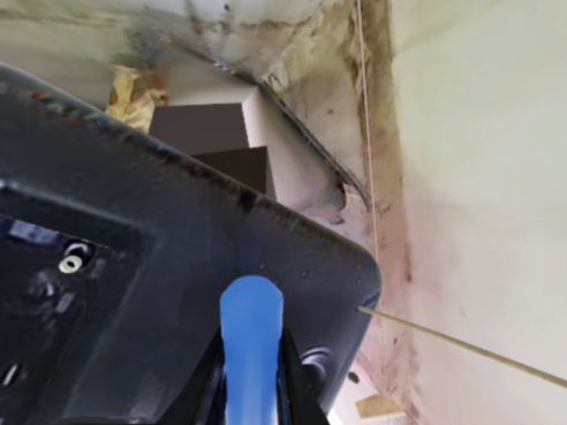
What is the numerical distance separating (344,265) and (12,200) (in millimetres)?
175

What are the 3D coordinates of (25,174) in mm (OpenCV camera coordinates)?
(-102, -15, 78)

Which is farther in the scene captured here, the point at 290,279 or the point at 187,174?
the point at 290,279

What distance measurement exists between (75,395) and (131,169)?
11.1 cm

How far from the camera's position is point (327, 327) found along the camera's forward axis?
0.529 feet

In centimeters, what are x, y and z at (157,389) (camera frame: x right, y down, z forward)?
(-7.0, 9.6, 11.4)

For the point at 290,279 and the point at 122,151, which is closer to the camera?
the point at 122,151

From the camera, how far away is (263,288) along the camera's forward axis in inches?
3.73

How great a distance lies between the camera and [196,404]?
67 millimetres

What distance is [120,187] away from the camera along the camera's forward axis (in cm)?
9.3

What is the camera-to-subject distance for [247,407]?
94mm

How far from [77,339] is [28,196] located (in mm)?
67

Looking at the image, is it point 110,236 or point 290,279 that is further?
point 290,279

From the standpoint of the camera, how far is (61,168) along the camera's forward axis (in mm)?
83

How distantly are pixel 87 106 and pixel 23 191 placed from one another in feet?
0.148

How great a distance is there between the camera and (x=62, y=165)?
0.272 feet

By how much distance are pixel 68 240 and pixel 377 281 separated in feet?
0.653

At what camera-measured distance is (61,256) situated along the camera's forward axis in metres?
0.099

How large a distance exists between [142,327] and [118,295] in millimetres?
21

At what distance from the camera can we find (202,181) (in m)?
0.111

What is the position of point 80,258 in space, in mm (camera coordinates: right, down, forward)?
(-102, 23, 101)
